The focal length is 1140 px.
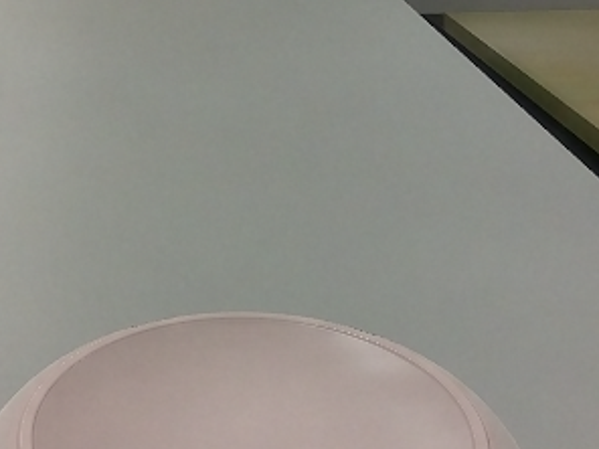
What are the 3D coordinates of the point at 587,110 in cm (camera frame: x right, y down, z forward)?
(17.2, -6.8, 70.4)

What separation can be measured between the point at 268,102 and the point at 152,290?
0.609 ft

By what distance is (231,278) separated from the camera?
13.65 inches

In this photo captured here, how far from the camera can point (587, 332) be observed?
327mm

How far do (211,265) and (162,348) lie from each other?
0.141 meters

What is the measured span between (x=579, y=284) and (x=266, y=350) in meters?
0.167

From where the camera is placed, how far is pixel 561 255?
1.222 feet

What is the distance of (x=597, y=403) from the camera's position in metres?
0.293

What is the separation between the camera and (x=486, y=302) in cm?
34.1

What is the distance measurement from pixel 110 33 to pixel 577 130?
0.287 metres

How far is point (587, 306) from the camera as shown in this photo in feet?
1.120

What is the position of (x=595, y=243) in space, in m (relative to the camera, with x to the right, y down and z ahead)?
(0.096, 0.006, 0.382)

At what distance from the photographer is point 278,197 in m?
0.406

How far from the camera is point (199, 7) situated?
0.660 metres

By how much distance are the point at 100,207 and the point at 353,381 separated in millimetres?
204

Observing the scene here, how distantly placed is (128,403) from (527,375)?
14.1cm

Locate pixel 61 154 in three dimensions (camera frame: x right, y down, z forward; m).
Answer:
(-0.092, -0.027, 0.436)

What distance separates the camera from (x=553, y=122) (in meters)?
0.741
